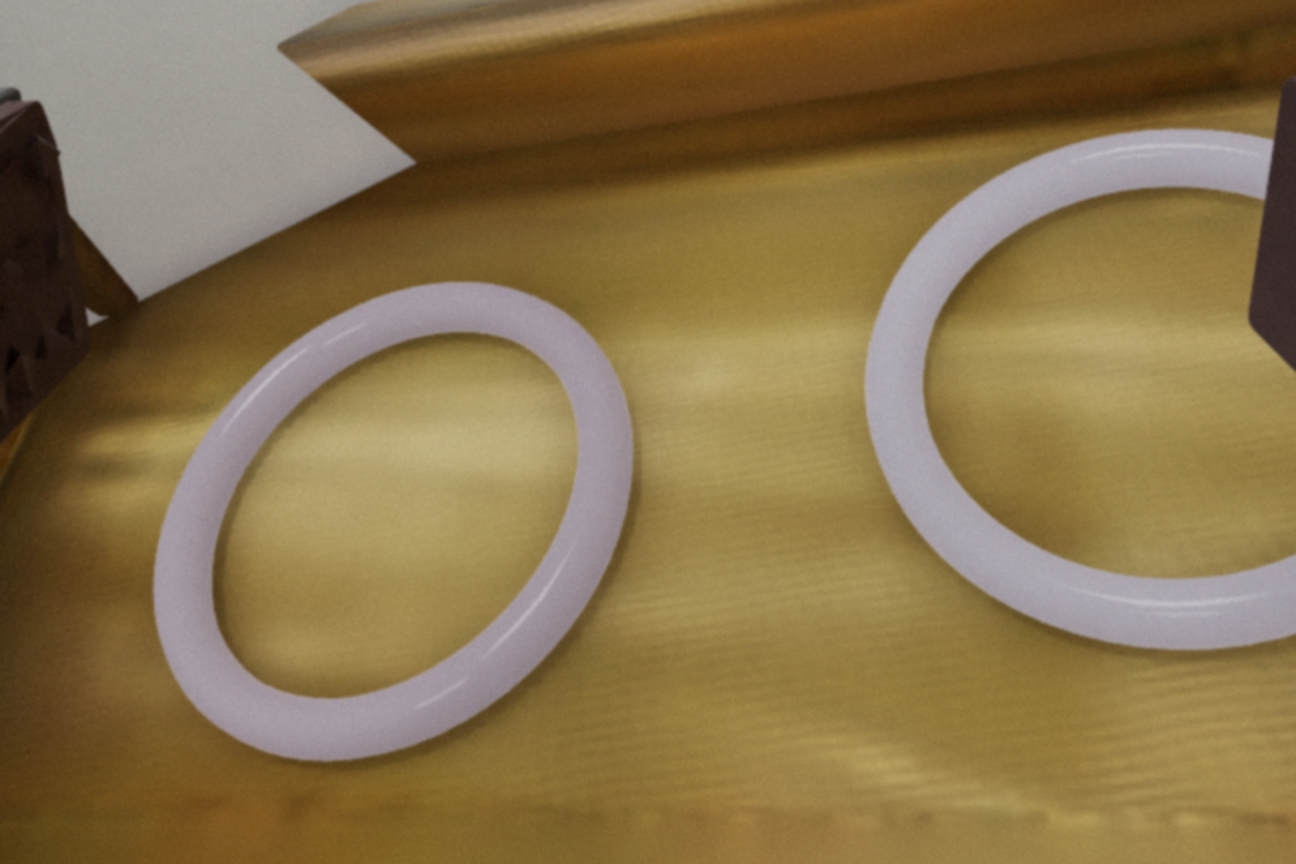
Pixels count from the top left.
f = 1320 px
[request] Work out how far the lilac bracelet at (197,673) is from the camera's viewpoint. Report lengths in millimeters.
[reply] 172 millimeters
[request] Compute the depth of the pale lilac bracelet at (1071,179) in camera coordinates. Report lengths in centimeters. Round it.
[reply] 18 centimeters
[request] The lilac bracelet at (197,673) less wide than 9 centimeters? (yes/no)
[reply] yes
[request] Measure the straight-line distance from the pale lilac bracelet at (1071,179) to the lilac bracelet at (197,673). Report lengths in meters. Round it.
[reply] 0.13 meters
